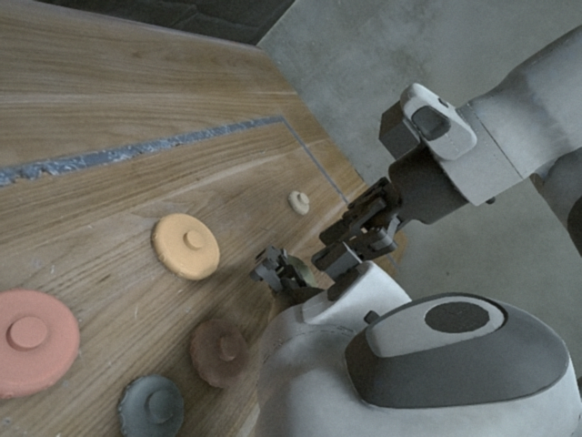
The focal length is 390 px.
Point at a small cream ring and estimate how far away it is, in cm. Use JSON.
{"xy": [300, 204], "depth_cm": 76.2}
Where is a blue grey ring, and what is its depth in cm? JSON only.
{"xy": [136, 415], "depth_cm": 33.2}
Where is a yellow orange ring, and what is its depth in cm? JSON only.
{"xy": [185, 232], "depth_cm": 49.4}
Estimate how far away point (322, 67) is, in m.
1.153
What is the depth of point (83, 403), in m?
0.325
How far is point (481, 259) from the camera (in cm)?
113.3
